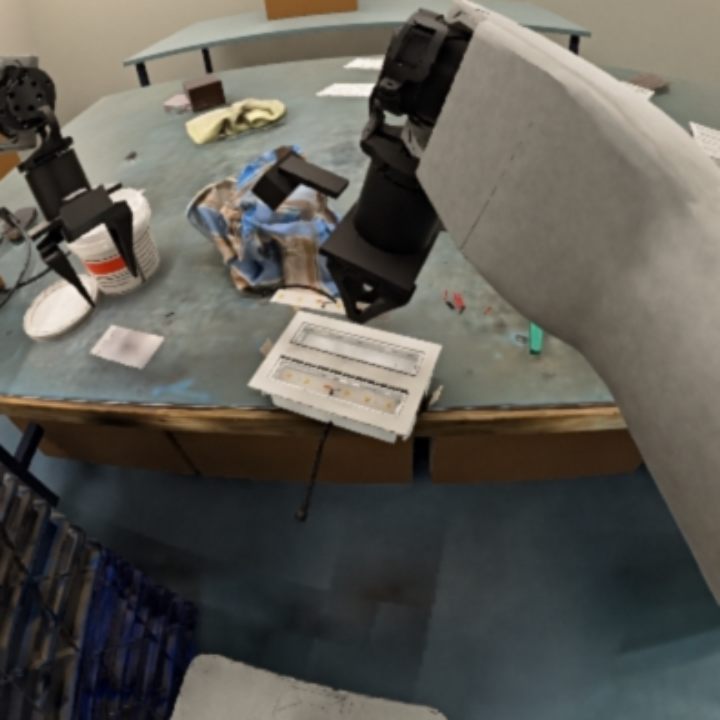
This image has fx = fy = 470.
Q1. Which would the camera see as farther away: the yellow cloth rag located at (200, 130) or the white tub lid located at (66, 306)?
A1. yellow cloth rag

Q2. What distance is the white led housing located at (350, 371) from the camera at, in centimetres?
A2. 43

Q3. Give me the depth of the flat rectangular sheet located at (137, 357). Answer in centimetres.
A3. 51

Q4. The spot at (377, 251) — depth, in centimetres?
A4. 31

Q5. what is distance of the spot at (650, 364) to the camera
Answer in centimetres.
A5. 12

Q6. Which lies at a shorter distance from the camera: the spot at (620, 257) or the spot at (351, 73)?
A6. spot at (620, 257)

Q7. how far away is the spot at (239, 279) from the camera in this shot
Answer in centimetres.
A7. 56

